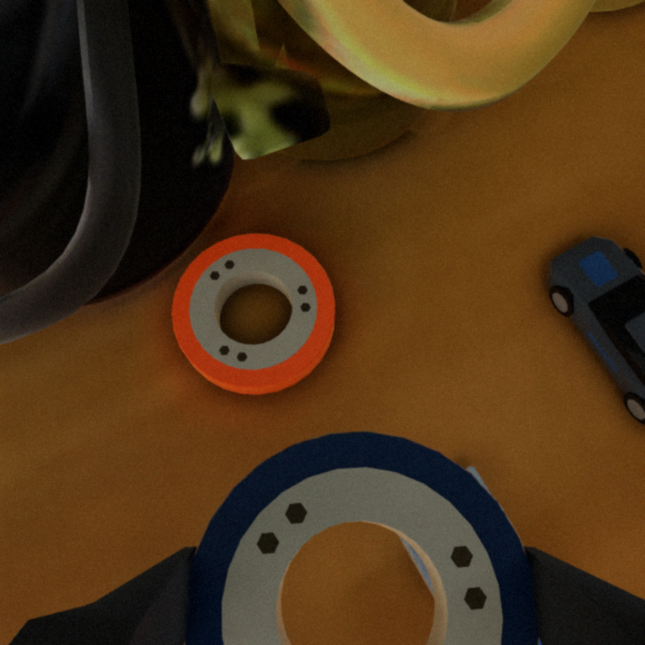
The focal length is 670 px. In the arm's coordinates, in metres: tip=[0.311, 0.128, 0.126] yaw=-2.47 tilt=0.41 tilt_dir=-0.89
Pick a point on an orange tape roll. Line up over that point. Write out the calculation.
Orange tape roll: at (202, 290)
Going straight down, the gripper lands at: (342, 546)
Error right in the image ≈ -0.045 m
Error up in the image ≈ 0.080 m
Image right, in the arm's axes = (cos(yaw), sin(yaw)) = (cos(-2.47), sin(-2.47)) = (-0.783, -0.622)
Image up, in the arm's axes = (-sin(yaw), cos(yaw)) = (0.622, -0.783)
Move = error right × image right + error up × image up = -0.045 × (-0.783, -0.622) + 0.080 × (0.622, -0.783) = (0.085, -0.035) m
Goal = tip + move = (0.311, 0.128) + (0.085, -0.035) = (0.396, 0.093) m
Distance to move = √(0.085² + (-0.035)²) = 0.092 m
Lined up before the move (within 0.02 m)? 0.092 ≥ 0.02, so no
